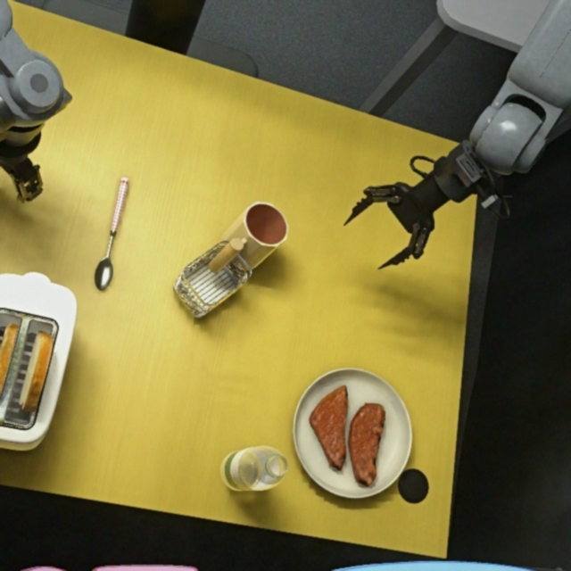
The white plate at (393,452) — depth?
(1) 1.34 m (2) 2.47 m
1

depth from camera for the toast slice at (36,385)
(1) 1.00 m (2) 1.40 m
1

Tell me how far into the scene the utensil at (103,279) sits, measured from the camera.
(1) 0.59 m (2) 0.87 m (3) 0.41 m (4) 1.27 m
4

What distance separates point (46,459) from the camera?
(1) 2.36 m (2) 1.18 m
2

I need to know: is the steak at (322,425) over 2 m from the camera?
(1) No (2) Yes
1

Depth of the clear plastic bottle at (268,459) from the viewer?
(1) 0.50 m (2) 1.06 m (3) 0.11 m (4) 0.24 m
2

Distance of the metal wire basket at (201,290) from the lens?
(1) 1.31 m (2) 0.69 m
1

